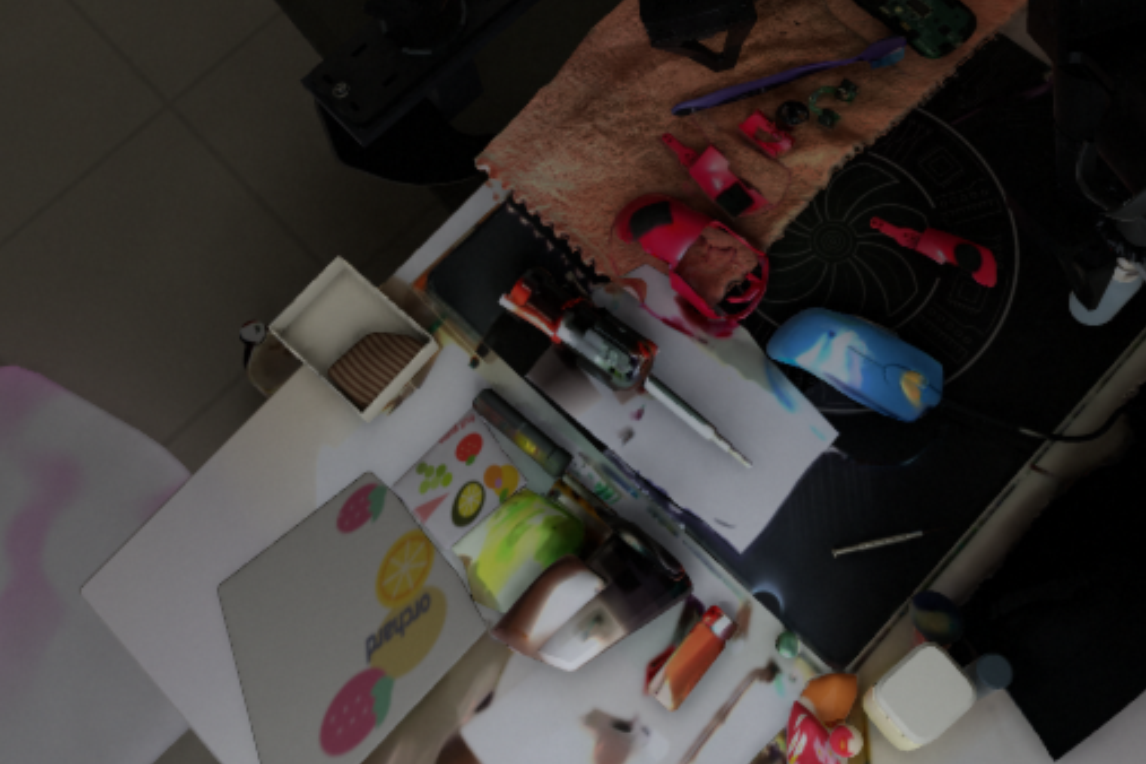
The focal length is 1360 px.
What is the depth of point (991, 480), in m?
0.89
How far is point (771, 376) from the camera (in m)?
0.94
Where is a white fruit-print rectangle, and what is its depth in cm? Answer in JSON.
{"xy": [317, 600], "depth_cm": 92.9}
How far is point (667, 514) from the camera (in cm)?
91.4
